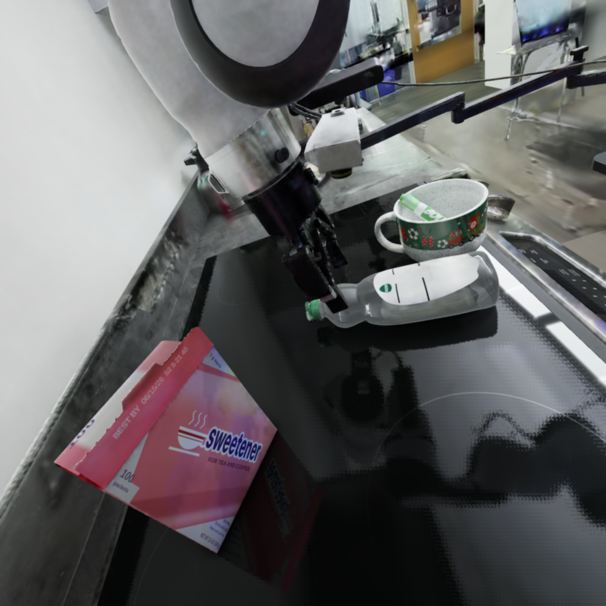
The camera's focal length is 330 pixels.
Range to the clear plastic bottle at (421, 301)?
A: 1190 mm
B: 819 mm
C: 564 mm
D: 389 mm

D

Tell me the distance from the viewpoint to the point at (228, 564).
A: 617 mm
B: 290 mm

B

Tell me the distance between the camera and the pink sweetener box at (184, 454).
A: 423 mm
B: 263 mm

B

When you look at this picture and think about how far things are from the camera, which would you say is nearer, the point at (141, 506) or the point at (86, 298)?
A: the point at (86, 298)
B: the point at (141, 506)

B

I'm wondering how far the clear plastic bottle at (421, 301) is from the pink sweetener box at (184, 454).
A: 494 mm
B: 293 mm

B

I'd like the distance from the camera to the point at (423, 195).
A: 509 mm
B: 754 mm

A

